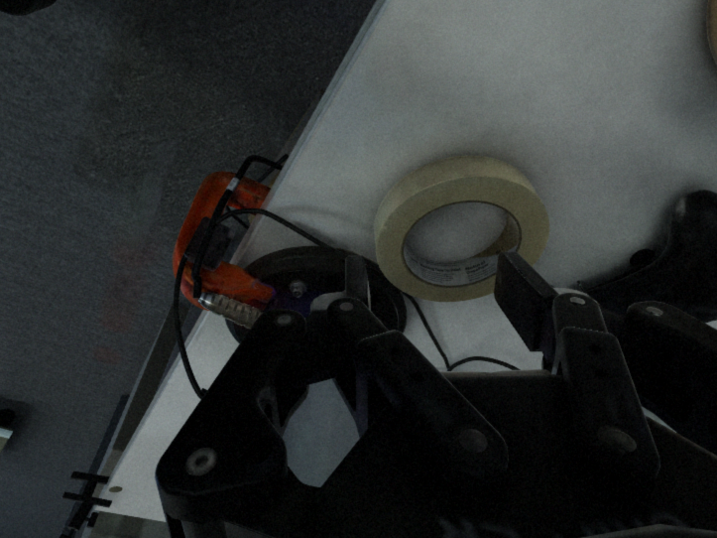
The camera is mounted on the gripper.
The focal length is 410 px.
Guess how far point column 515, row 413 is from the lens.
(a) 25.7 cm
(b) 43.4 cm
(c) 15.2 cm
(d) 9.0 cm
d
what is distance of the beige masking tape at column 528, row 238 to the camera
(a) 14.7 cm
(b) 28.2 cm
b
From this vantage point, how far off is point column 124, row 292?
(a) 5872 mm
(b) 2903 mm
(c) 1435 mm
c
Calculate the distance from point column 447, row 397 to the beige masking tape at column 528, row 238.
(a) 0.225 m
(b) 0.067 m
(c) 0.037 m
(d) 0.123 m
a
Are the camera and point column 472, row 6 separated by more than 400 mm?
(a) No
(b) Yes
a
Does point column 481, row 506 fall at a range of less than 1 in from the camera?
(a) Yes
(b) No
b
